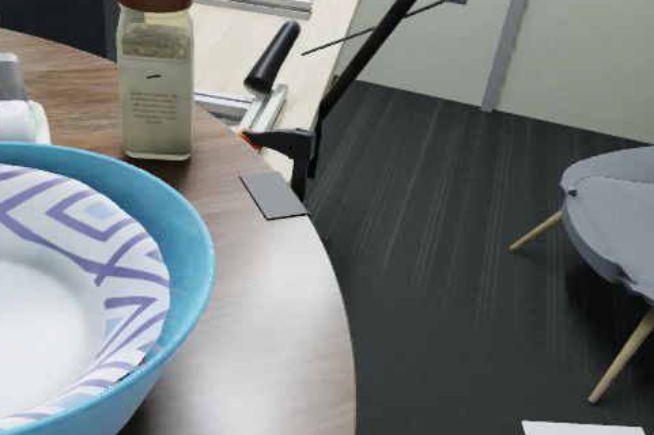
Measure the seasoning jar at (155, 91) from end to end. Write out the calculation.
True span ≈ 8.9 cm
Edges: (155, 13), (155, 158)
Span in the image = 158 − 13 = 145 px
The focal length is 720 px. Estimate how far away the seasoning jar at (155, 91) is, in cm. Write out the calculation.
Distance = focal length × true span ÷ span in the image = 720 × 8.9 ÷ 145 = 44.2 cm
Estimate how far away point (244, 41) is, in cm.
130.9
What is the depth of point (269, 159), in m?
0.98
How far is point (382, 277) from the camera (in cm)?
208.6
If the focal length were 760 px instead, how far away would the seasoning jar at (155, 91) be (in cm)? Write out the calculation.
Distance = focal length × true span ÷ span in the image = 760 × 8.9 ÷ 145 = 46.6 cm
